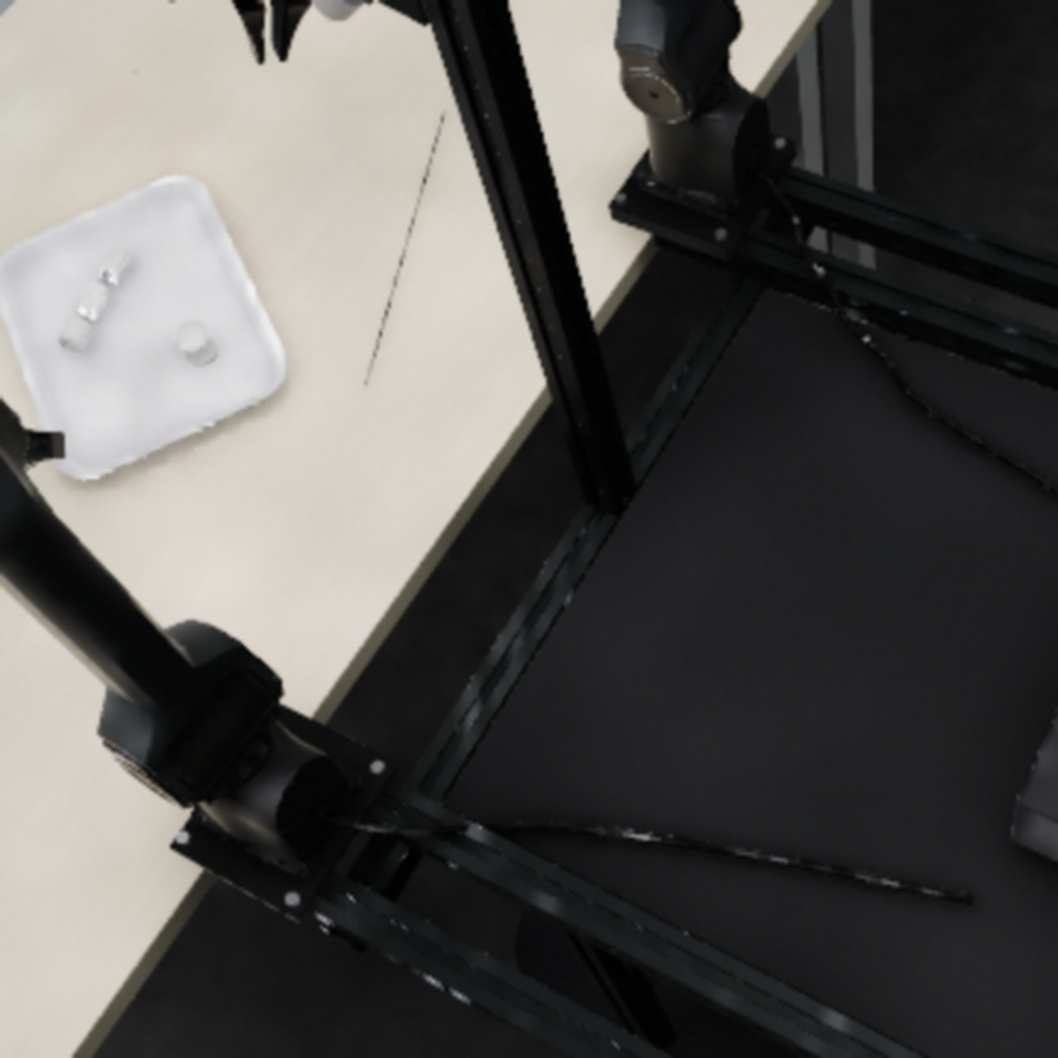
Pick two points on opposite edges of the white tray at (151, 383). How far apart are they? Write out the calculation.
Physical span: about 20.0 cm
Opposite edges: (23, 377), (246, 273)
Span in the image = sqrt((246 - 23)^2 + (377 - 273)^2) = 246 px
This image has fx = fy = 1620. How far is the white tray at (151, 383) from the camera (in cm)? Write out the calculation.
Distance from the camera = focal length * physical span / span in the image = 1620 * 20.0 / 246 = 131.7 cm
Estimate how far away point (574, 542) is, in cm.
123.9
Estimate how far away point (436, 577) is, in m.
2.08
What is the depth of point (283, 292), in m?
1.37
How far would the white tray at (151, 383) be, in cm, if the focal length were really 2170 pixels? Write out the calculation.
Distance from the camera = focal length * physical span / span in the image = 2170 * 20.0 / 246 = 176.4 cm
